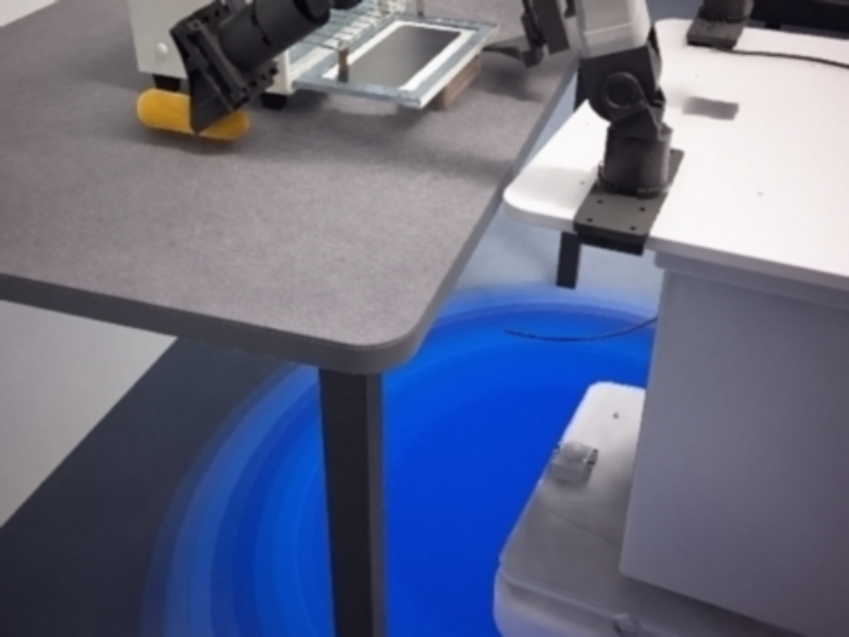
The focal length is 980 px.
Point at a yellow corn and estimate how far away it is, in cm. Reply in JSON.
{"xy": [171, 113], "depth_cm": 106.2}
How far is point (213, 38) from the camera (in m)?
0.979
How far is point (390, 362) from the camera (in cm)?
78.4
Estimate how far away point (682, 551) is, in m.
1.274
